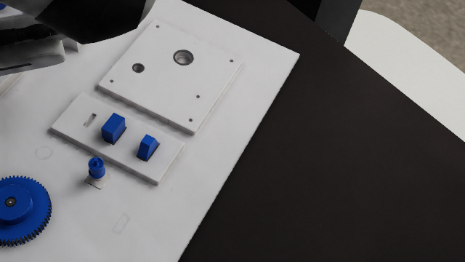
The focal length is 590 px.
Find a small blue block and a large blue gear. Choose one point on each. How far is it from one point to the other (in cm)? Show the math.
Small blue block: pixel (144, 152), depth ≈ 53.5 cm
Large blue gear: pixel (21, 221), depth ≈ 48.8 cm
Offset across the image ≈ 11.1 cm
Depth offset = 53.5 - 48.8 = 4.7 cm
Straight-line distance = √(offset across the image² + depth offset²) = √(11.1² + 4.7²) = 12.1 cm
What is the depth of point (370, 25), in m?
1.39
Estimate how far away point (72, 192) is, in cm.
52.1
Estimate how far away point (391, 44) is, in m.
1.37
